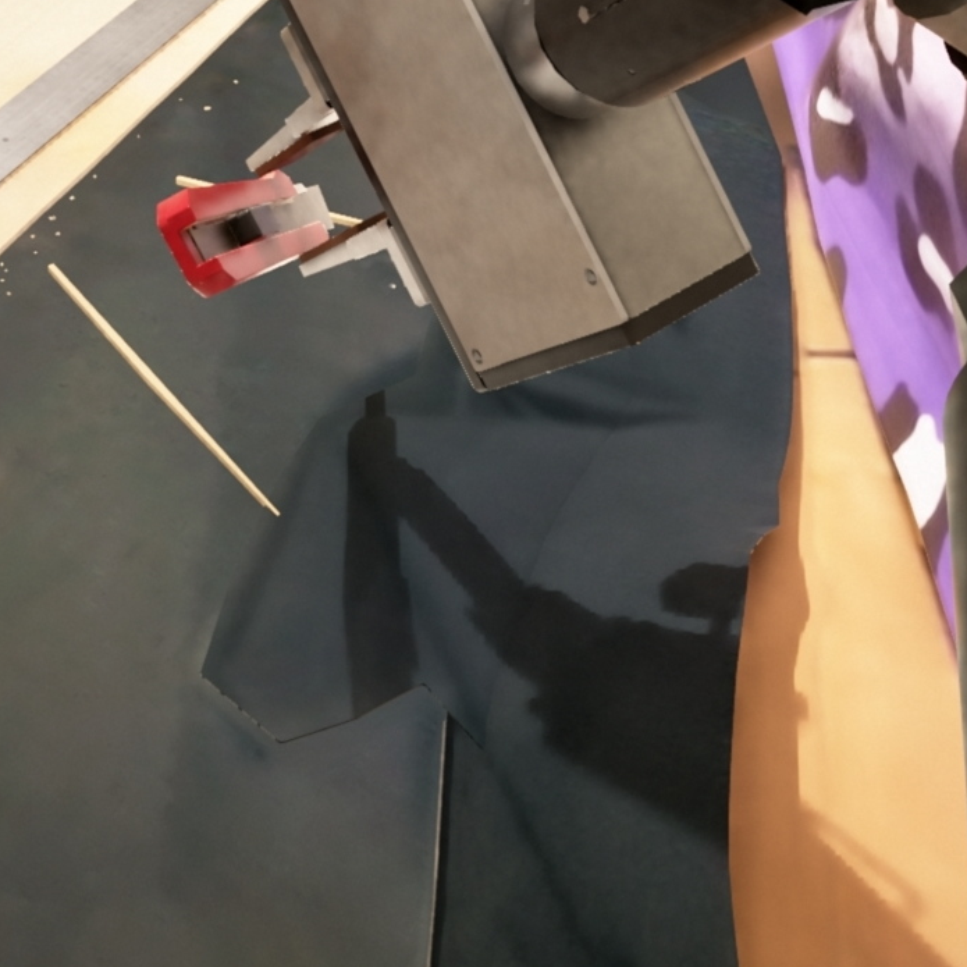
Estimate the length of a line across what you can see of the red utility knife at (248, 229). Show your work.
Actual size: about 2.8 cm
Opposite edges: (228, 183), (267, 271)
Size in the image = sqrt((267 - 228)^2 + (271 - 183)^2) = 96 px
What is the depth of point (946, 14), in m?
0.359
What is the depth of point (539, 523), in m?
0.632
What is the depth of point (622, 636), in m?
0.581
